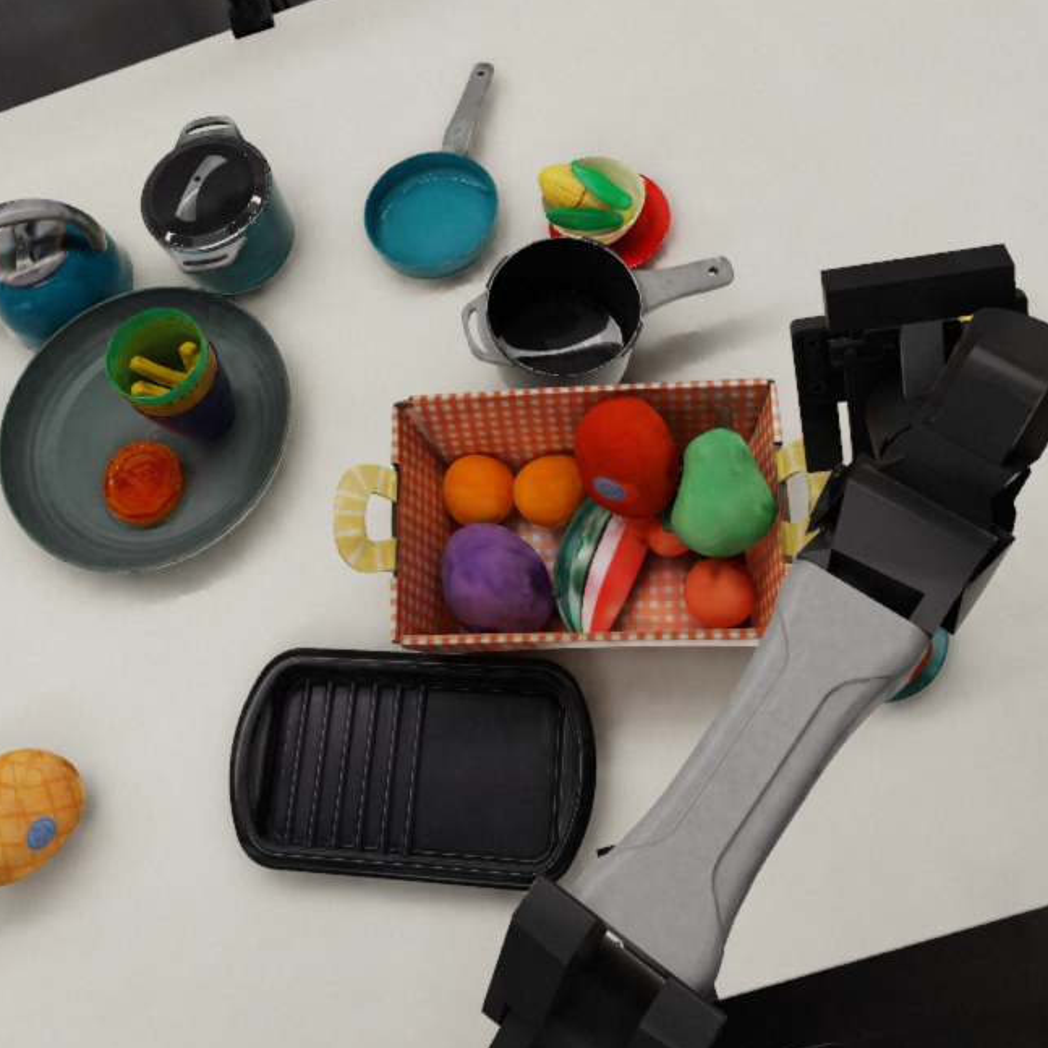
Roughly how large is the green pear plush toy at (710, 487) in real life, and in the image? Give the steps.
Real size ≈ 7.9 cm
Endpoints: (689, 443), (742, 552)
Apparent size = sqrt((742 - 689)^2 + (552 - 443)^2) = 121 px
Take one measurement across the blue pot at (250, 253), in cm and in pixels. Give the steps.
Real size ≈ 10.4 cm
Endpoints: (188, 277), (286, 202)
Apparent size = sqrt((286 - 188)^2 + (277 - 202)^2) = 123 px
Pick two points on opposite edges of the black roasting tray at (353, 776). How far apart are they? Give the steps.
Real size ≈ 25.8 cm
Endpoints: (230, 759), (595, 777)
Apparent size = sqrt((595 - 230)^2 + (777 - 759)^2) = 365 px
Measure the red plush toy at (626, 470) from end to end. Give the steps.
Real size ≈ 8.3 cm
Endpoints: (626, 396), (626, 518)
Apparent size = 518 - 396 = 122 px
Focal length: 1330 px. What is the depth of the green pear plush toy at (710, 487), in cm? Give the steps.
Distance = focal length * real size / apparent size = 1330 * 7.9 / 121 = 86.8 cm
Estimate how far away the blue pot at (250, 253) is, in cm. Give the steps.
Distance = focal length * real size / apparent size = 1330 * 10.4 / 123 = 112.5 cm
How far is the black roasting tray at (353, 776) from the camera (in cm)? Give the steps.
Distance = focal length * real size / apparent size = 1330 * 25.8 / 365 = 94.0 cm
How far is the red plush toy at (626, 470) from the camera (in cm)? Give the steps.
Distance = focal length * real size / apparent size = 1330 * 8.3 / 122 = 90.5 cm
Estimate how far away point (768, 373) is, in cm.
101.5
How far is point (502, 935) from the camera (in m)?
0.892
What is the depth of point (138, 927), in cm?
94.5
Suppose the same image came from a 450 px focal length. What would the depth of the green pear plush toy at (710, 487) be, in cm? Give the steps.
Distance = focal length * real size / apparent size = 450 * 7.9 / 121 = 29.4 cm
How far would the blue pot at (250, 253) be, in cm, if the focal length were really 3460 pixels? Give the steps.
Distance = focal length * real size / apparent size = 3460 * 10.4 / 123 = 292.6 cm
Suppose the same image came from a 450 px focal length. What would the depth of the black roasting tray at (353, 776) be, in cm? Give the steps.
Distance = focal length * real size / apparent size = 450 * 25.8 / 365 = 31.8 cm
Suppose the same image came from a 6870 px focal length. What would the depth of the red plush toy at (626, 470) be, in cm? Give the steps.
Distance = focal length * real size / apparent size = 6870 * 8.3 / 122 = 467.4 cm
